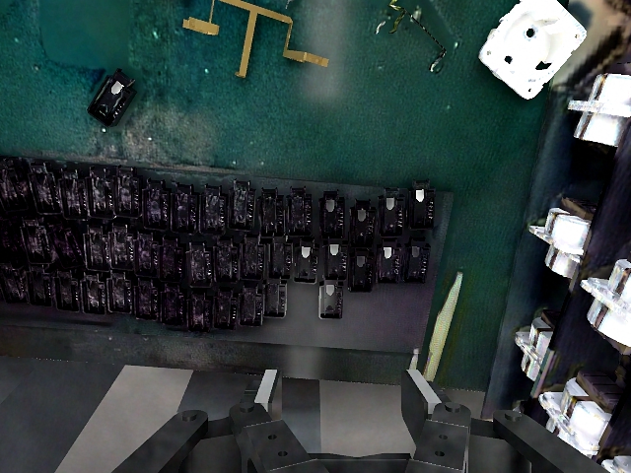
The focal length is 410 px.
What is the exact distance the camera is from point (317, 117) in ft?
0.897

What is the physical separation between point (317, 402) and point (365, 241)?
0.672 feet

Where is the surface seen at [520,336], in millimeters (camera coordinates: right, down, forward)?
(157, 77, 317)

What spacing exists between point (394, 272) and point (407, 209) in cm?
4.8

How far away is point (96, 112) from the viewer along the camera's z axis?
0.887 ft

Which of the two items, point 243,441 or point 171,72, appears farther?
point 171,72

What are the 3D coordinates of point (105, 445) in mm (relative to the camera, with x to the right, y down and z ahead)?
(-705, 701, 1385)

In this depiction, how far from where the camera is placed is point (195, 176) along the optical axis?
0.282 metres

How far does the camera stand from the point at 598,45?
25.5cm

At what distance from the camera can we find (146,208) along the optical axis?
0.942 feet

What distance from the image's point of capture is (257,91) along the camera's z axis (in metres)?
0.267

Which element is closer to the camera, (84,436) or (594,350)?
(594,350)

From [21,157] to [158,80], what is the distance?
0.355 feet

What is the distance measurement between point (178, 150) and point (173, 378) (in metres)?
1.180

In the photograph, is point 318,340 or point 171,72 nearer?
point 171,72

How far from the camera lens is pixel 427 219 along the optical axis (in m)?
0.293

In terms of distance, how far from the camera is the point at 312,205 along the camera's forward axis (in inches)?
11.42

